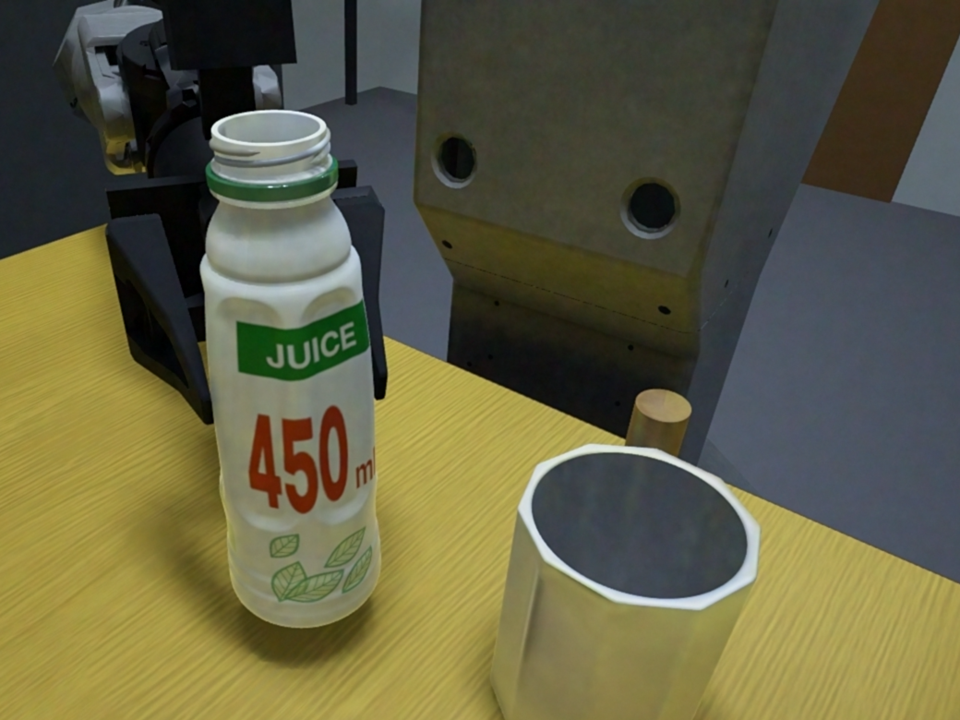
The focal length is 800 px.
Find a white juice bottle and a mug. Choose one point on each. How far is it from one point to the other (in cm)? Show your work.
White juice bottle: at (309, 527), depth ≈ 30.1 cm
Mug: at (596, 616), depth ≈ 26.0 cm
Offset in the image plane ≈ 10.0 cm
Depth offset = 30.1 − 26.0 = 4.1 cm
Straight-line distance = √(offset in the image plane² + depth offset²) = √(10.0² + 4.1²) = 10.8 cm
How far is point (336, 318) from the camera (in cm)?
26.1
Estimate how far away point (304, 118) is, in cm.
25.1
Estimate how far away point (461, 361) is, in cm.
62.3
